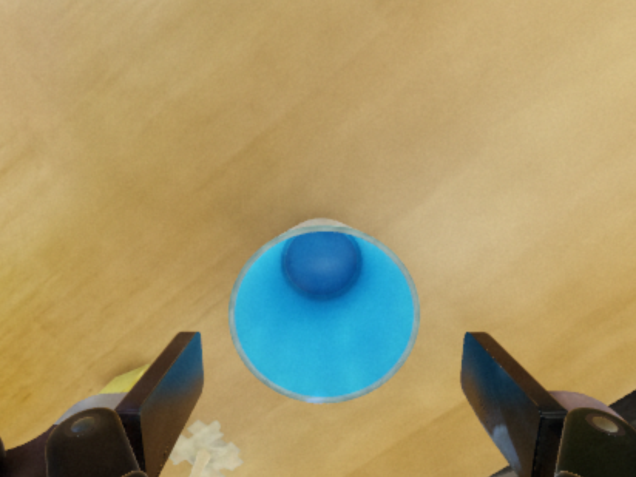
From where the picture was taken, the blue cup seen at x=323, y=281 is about 218 millimetres away.
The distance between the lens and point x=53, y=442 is 61 millimetres.
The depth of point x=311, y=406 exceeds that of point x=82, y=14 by 57 millimetres.
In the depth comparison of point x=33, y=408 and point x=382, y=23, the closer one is point x=382, y=23.
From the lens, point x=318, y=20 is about 186 millimetres away.
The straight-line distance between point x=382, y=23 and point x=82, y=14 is 168 millimetres.
